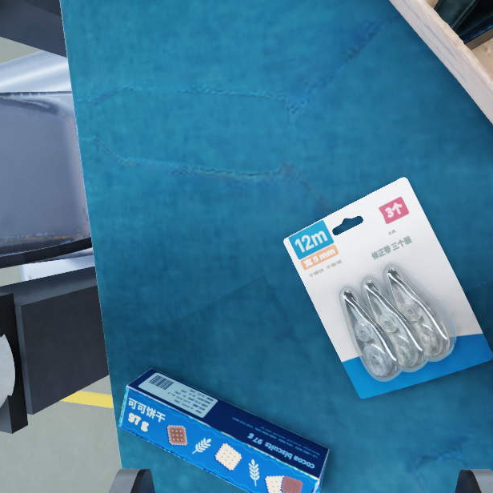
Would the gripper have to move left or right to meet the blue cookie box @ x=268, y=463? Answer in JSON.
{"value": "left"}

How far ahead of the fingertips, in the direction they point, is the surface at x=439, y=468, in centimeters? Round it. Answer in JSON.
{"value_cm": 20}

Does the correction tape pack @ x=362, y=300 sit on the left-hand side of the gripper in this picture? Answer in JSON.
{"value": false}

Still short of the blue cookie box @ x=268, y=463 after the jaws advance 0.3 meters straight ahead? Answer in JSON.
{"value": false}

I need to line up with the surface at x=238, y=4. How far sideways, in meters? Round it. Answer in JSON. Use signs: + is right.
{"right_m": -0.05}

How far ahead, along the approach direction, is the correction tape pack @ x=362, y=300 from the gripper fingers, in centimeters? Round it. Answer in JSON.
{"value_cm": 25}

